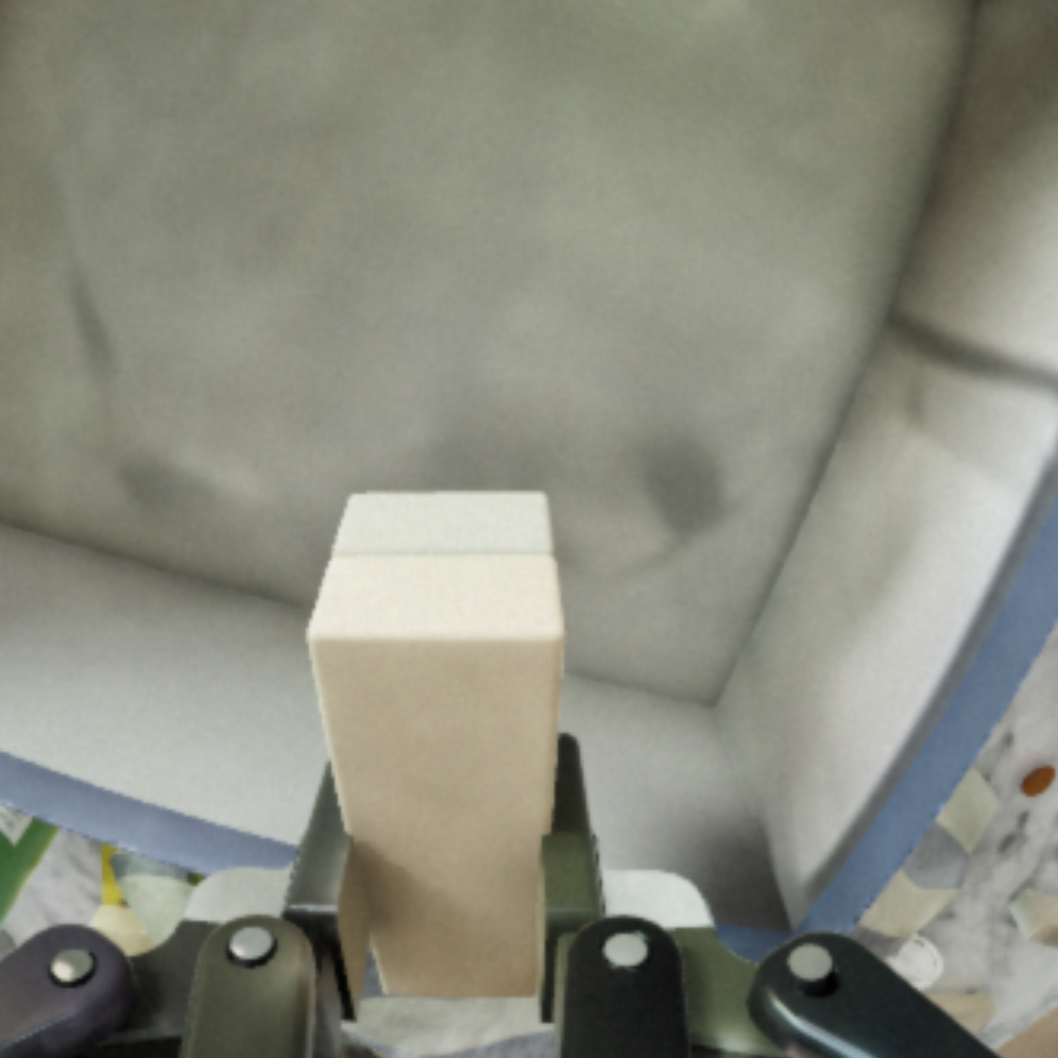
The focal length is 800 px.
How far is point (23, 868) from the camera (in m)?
0.23
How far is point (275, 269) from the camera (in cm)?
21.0
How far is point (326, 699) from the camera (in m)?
0.08
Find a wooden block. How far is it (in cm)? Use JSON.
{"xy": [444, 683], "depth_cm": 7.8}
